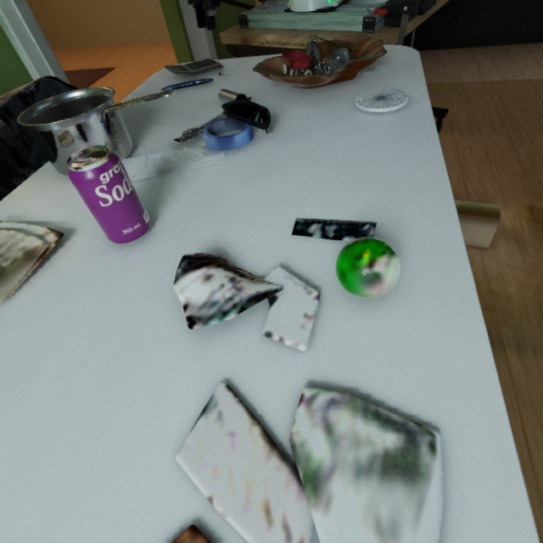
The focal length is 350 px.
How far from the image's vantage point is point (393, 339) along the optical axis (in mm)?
338

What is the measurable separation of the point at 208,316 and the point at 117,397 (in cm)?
11.4

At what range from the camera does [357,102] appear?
2.298 feet

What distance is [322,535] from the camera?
233 millimetres

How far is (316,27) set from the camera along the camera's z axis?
109.1cm

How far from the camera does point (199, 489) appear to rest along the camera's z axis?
27.1 cm

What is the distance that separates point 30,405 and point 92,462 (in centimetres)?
10.0

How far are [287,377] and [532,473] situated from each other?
0.91 meters

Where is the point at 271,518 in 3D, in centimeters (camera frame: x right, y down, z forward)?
(0.0, 17.6, 24.8)

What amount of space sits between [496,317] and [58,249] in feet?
4.13

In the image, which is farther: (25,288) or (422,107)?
(422,107)

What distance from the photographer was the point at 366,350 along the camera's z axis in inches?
13.13

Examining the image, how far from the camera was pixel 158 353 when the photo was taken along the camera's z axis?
36.4cm

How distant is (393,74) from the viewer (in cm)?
80.0

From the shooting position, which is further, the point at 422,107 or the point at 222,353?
the point at 422,107

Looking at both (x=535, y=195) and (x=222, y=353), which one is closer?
(x=222, y=353)

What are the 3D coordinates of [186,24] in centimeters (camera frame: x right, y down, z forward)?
(-57.0, -165.2, 232.4)
